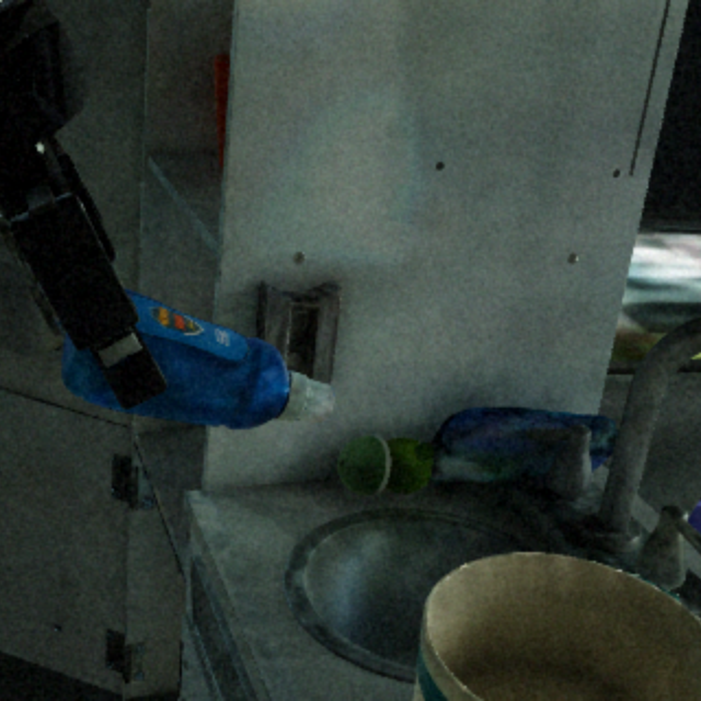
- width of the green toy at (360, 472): 3.3 cm
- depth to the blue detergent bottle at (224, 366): 47.5 cm
